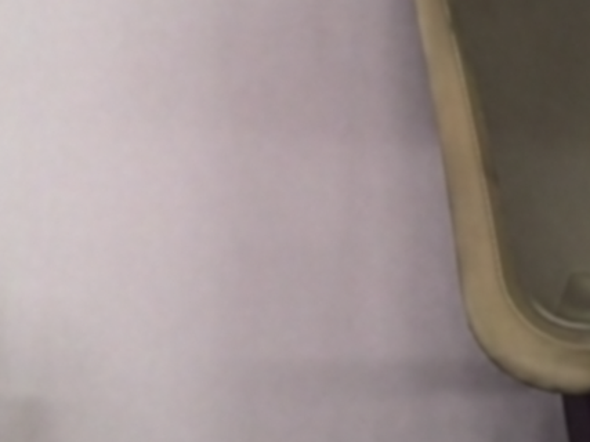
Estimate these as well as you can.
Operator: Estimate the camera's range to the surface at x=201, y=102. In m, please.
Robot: The surface at x=201, y=102 sits about 0.160 meters away.
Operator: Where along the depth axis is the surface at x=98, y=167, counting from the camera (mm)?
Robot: Its depth is about 150 millimeters.
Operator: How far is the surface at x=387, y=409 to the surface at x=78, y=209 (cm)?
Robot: The distance is about 7.4 centimeters.
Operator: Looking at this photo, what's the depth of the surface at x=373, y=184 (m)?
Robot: That's 0.150 meters.
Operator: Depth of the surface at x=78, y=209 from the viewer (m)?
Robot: I'd say 0.145 meters.
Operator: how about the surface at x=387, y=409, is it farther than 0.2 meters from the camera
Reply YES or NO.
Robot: NO
